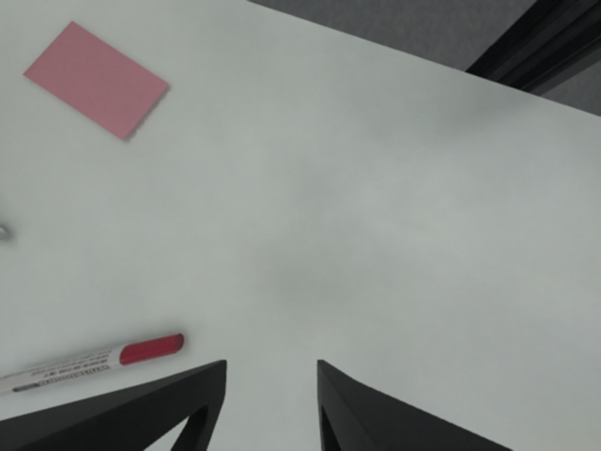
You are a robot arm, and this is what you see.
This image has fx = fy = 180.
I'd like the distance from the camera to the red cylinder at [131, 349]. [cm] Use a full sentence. The depth of the red cylinder at [131, 349] is 15.3 cm.
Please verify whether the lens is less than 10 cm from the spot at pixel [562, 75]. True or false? false
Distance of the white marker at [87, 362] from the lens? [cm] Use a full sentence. In camera coordinates, the white marker at [87, 362] has a depth of 15.0 cm.
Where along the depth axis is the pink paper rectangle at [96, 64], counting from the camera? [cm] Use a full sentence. From the lens, the pink paper rectangle at [96, 64] is about 18.5 cm away.
